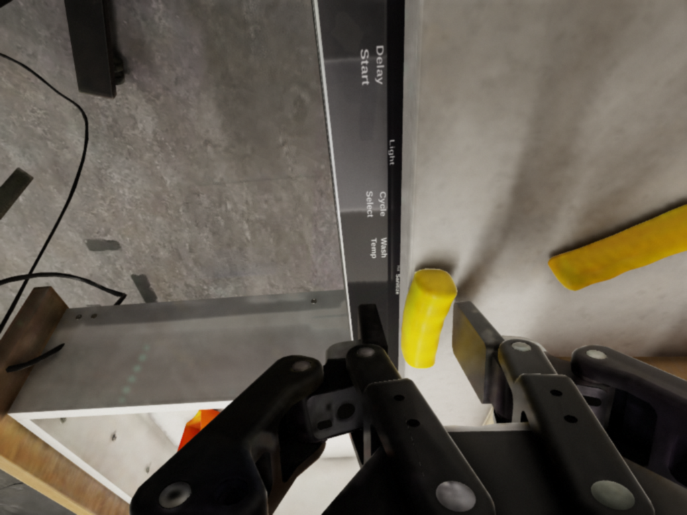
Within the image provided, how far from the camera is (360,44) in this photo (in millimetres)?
167

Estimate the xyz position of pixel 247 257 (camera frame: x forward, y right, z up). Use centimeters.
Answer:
(138.4, -30.2, -0.1)

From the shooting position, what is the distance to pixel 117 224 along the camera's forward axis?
1278 mm

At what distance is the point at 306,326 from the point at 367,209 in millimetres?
222

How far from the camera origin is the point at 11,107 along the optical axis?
1.023 m

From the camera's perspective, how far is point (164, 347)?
0.417m

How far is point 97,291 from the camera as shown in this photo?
1483 mm

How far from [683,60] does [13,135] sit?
1.331 metres

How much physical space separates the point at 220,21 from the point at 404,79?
0.915 m

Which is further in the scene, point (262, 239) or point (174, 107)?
point (262, 239)

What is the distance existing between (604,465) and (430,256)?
92 mm

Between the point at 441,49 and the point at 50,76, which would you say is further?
the point at 50,76

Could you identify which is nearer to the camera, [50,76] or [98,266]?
[50,76]

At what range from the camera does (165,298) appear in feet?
4.975

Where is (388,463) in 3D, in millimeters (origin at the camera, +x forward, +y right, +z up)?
(87, 9, -40)

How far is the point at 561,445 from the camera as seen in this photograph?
0.264ft

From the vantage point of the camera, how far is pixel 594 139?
127mm
